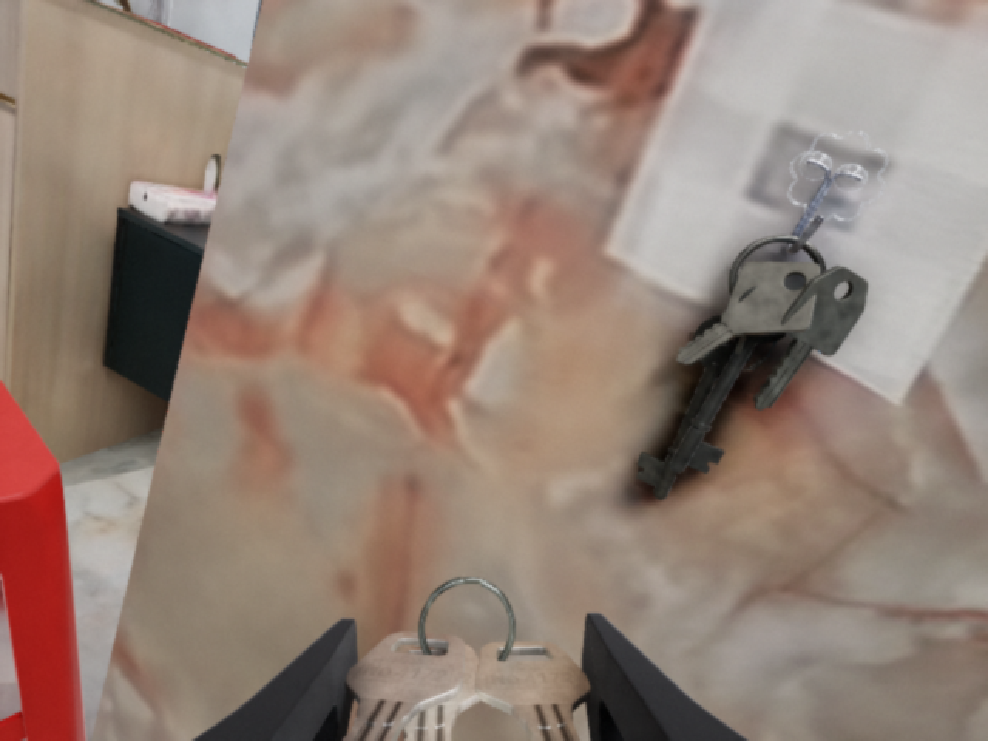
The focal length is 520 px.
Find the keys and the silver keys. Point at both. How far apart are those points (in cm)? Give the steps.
Keys: pixel (815, 306), depth ≈ 14.9 cm
Silver keys: pixel (419, 698), depth ≈ 9.0 cm
Gap in the image plane ≈ 12.9 cm
Depth gap = 14.9 − 9.0 = 5.9 cm
Total distance = √(gap in the image plane² + depth gap²) = √(12.9² + 5.9²) = 14.2 cm
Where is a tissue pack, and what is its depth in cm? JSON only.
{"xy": [158, 203], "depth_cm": 101.3}
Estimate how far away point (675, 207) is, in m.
0.17
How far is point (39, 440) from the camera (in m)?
0.59
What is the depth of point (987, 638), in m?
0.17
